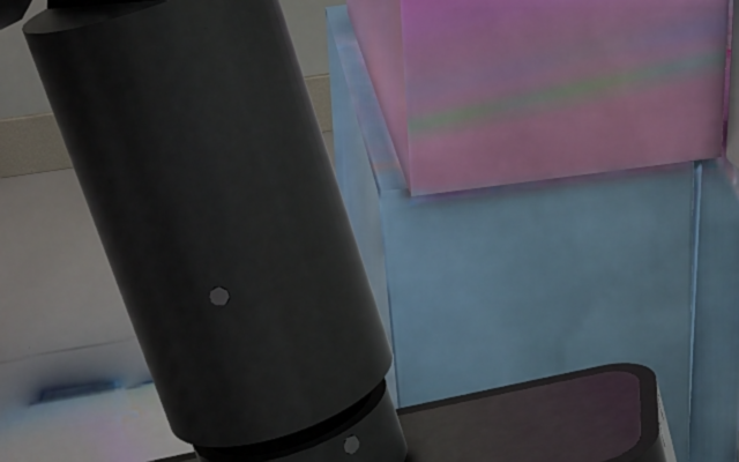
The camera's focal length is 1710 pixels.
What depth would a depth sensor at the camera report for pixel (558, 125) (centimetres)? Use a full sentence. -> From the viewpoint of this photo, pixel (558, 125) is 53.7 cm away.
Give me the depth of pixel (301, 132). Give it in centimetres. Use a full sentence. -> From where the picture was taken, pixel (301, 132) is about 32.5 cm away.
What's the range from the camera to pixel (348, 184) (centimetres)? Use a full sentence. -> Seen from the camera, pixel (348, 184) lies at a depth of 67.1 cm.
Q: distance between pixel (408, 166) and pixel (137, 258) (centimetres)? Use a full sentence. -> The straight-line distance between pixel (408, 166) and pixel (137, 258) is 22.5 cm.
